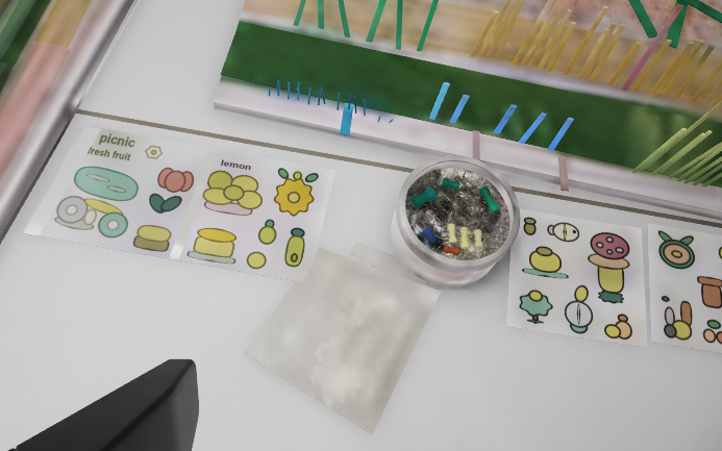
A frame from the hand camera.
Going by depth from the camera, is the point at (640,51) the nearer one relative to the translucent packet at (377,311)? (Y/N)
N

Of the point at (182,383) and the point at (420,309), which sits deeper in the scene?
The point at (420,309)

Please tell me the depth of the cartoon sticker sheet at (169,213) as seen from the camera. Use millimetres.
Roughly 359 mm

Which of the two, the point at (227,392) or the point at (212,1), is further from the camera?
The point at (212,1)

Is the camera more than 240 mm away from the point at (247,253)? (Y/N)
Y

At what distance from the camera does the point at (20,243) appear? Use millimetres.
Roughly 347 mm

Please compute the straight-line distance between the translucent packet at (377,311) and the point at (247,253). Use millimetres.
Roughly 73 mm

If you measured straight from the cartoon sticker sheet at (169,213) to the point at (227,392) with a ruler, what would you get? Use millimetres.
Roughly 99 mm

